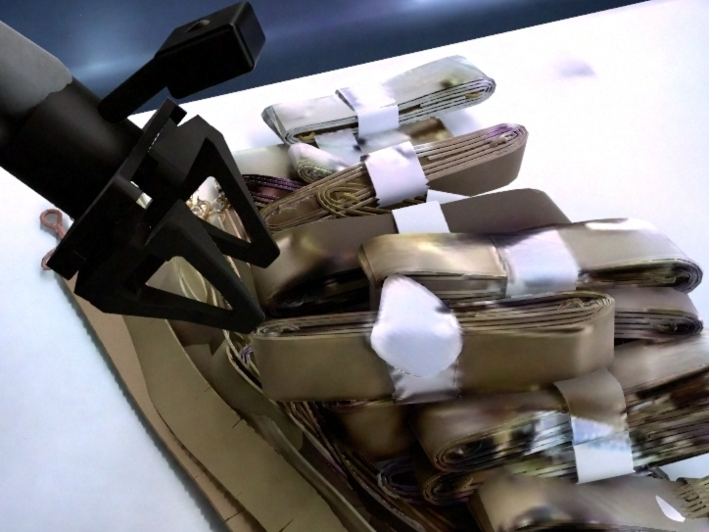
In this picture, how far from the camera is the spot at pixel 108,348? Report lengths in centimetres.
57.0 cm
between the spot at pixel 587,397 and the spot at pixel 224,64 which is further from camera
The spot at pixel 587,397
please estimate depth for the wrapped strap seen at 490,429
Report lengths in centimetres.
44.8 cm
Say the depth of the spot at pixel 337,362. Report lengths in centimetres.
47.2 cm
